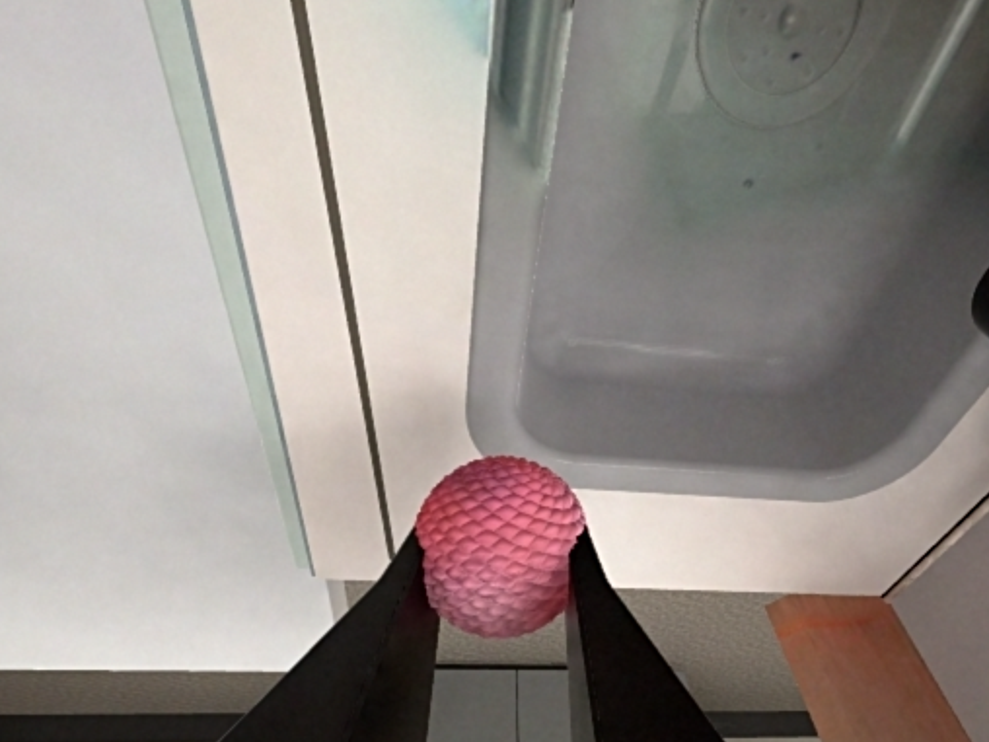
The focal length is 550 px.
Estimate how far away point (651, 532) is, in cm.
24.2
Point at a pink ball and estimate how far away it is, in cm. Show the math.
Pixel: (476, 546)
Endpoints: (473, 634), (517, 458)
Size in the image = sqrt((517 - 473)^2 + (634 - 458)^2) = 181 px
True size: about 3.8 cm
Depth = focal length * true size / size in the image = 550 * 3.8 / 181 = 11.5 cm
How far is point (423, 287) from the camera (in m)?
0.158
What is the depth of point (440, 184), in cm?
14.0
